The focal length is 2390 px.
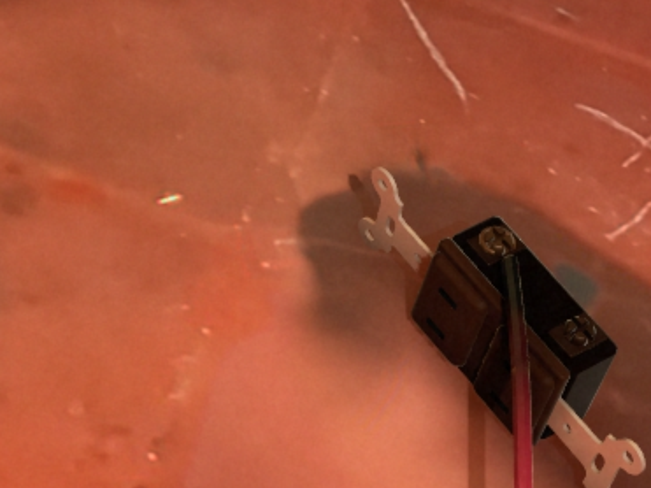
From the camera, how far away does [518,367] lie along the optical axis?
57.0 cm

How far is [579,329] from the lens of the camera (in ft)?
1.930

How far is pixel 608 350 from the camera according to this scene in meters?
0.588

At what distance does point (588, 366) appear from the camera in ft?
1.918

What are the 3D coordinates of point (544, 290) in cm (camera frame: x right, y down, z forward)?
(5.4, 1.2, 59.6)

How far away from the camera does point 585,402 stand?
0.602m

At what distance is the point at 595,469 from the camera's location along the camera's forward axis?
1.928 ft

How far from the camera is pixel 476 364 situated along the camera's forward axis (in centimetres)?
60.6

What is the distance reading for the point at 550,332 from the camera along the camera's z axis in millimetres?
587

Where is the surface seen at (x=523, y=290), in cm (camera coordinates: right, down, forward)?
(4.9, 1.2, 59.5)

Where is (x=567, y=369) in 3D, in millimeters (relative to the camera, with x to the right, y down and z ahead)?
(59, 30, 582)

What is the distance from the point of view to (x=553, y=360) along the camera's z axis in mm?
582
